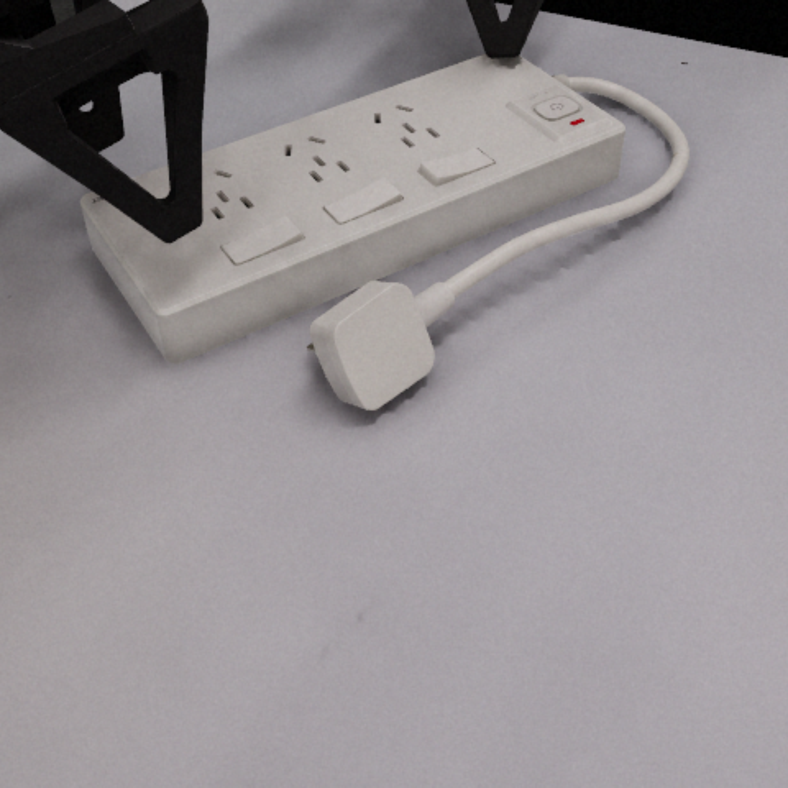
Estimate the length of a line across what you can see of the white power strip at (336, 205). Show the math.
Real size ≈ 21.3 cm
Edges: (116, 284), (605, 111)
Apparent size = √((605 − 116)² + (284 − 111)²) = 519 px
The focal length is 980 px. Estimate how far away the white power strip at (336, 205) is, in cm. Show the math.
Depth = focal length × real size / apparent size = 980 × 21.3 / 519 = 40.2 cm
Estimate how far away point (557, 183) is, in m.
0.406
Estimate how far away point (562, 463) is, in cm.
31.9
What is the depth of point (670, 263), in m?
0.385
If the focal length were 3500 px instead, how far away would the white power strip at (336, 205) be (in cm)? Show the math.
Depth = focal length × real size / apparent size = 3500 × 21.3 / 519 = 143.6 cm
